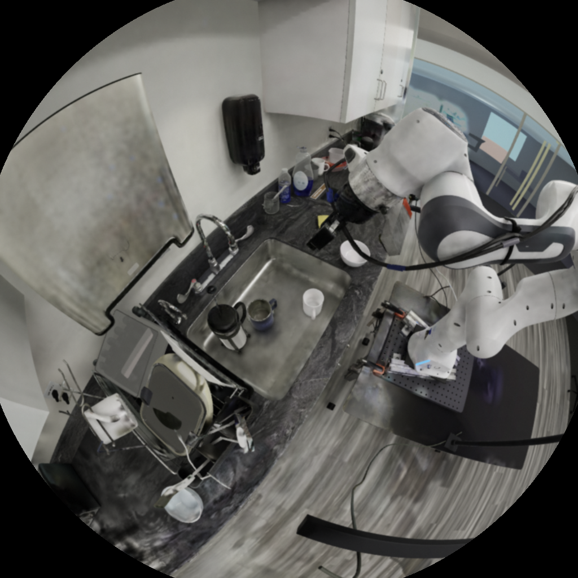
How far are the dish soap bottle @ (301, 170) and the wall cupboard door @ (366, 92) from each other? 477 mm or so.
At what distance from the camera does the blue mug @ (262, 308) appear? Its depth is about 836 mm.
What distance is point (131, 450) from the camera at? Maybe 426 mm.
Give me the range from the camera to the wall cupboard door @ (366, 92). Looks like 537 mm.
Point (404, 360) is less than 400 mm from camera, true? No.
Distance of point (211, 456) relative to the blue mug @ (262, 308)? ~569 mm
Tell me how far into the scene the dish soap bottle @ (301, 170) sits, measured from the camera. Around 904 mm.
